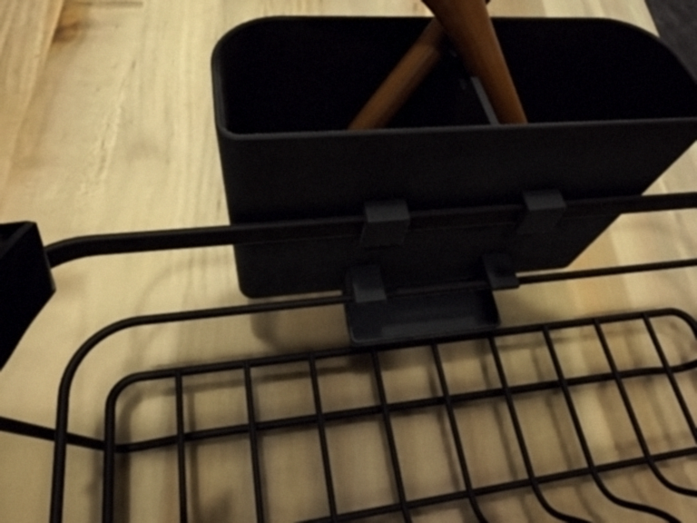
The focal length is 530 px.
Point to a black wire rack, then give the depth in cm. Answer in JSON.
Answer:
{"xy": [58, 461], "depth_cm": 16.2}

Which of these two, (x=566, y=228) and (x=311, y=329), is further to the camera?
(x=311, y=329)

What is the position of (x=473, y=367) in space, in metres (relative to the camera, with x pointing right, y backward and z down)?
(0.059, -0.252, 0.050)

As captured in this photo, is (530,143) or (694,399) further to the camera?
(694,399)

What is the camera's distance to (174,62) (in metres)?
0.31

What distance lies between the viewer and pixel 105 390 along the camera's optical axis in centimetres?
22.5

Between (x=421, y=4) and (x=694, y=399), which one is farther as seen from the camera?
(x=421, y=4)

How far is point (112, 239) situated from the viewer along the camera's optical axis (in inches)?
5.98

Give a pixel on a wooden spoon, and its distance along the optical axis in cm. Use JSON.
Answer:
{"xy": [380, 106], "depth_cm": 17.2}

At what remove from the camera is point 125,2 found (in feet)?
1.08

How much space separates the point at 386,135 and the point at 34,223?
0.09 m

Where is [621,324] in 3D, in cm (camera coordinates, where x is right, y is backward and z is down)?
(14.0, -27.4, 3.2)

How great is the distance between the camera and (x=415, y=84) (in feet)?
0.55

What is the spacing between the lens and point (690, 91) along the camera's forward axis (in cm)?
17.2

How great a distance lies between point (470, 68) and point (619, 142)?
0.166ft

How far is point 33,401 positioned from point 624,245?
0.30 metres

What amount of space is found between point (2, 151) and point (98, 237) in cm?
16.6

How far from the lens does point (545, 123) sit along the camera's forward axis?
15.0 cm

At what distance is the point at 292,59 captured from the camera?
0.568 feet
